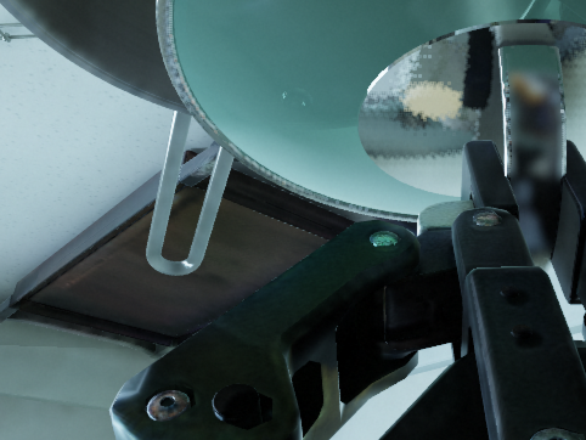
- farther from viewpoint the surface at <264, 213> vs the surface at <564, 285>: the surface at <264, 213>
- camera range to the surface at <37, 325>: 36.1 inches
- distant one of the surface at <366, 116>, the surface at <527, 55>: the surface at <366, 116>
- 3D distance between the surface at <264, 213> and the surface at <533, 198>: 18.1 inches
